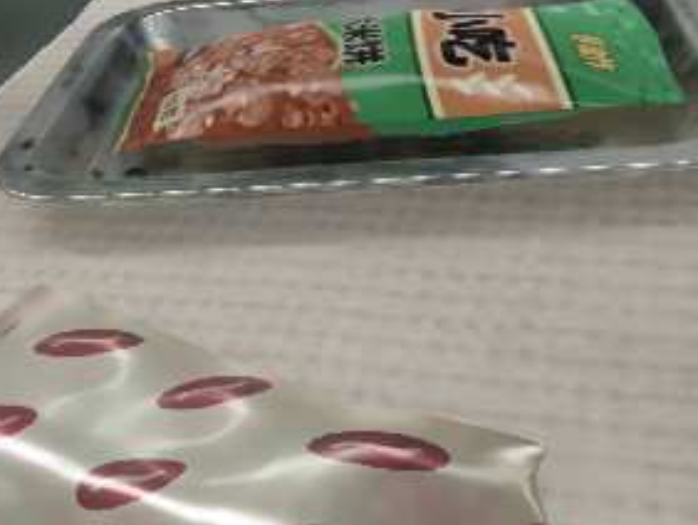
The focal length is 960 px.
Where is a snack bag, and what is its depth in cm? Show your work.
Position in the image: (226, 80)
Edge pixels: (131, 94), (663, 56)
Size in the image = sqrt((663 - 131)**2 + (94 - 56)**2) = 533 px
Real size ~ 20.5 cm
Distance from the camera = focal length * real size / size in the image = 960 * 20.5 / 533 = 36.9 cm
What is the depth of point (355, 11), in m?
0.449
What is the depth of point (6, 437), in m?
0.200
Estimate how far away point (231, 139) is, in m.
0.359
